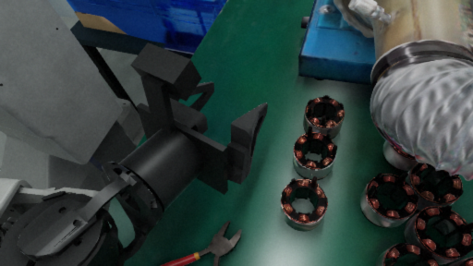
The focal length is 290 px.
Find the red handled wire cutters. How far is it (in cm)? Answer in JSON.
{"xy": [219, 241], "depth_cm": 32.0}
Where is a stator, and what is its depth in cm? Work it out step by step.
Pixel: (306, 223)
Edges: (304, 179), (304, 231)
Apparent size = 231 − 179 = 52 px
Actual size ≈ 5.6 cm
Distance = focal length × actual size ÷ apparent size = 290 × 5.6 ÷ 52 = 31.2 cm
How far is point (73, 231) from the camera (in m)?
0.186
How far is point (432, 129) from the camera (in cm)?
18.7
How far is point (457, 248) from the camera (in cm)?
26.6
